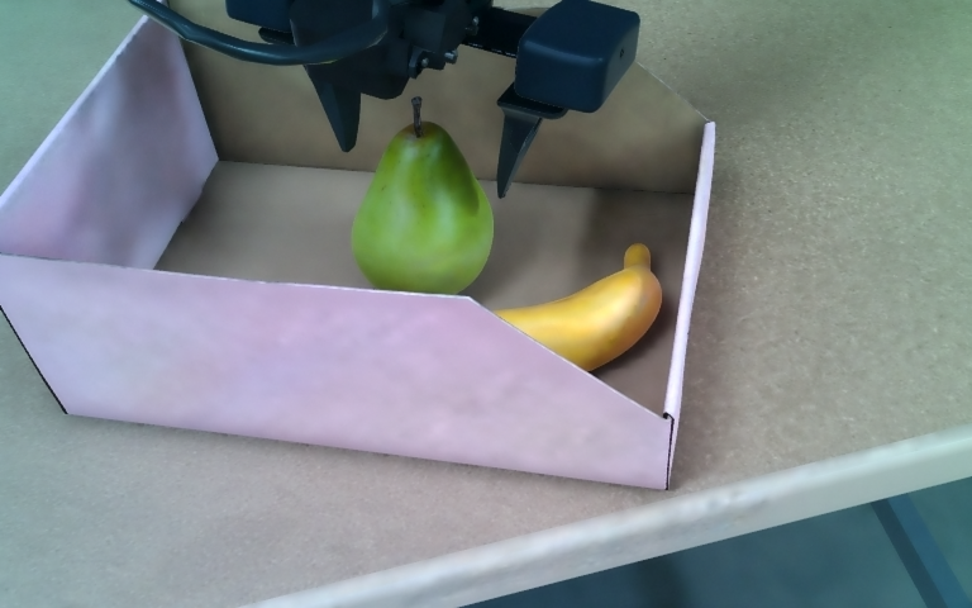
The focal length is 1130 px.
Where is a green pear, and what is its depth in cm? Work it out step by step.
Position in the image: (420, 179)
Edge pixels: (372, 181), (493, 235)
Apparent span = sqrt((493 - 372)^2 + (235 - 181)^2) = 133 px
True span: about 6.8 cm
Depth = focal length * true span / apparent span = 1130 * 6.8 / 133 = 57.8 cm
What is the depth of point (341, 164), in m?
0.682
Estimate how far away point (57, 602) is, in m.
0.495
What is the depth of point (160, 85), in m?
0.624
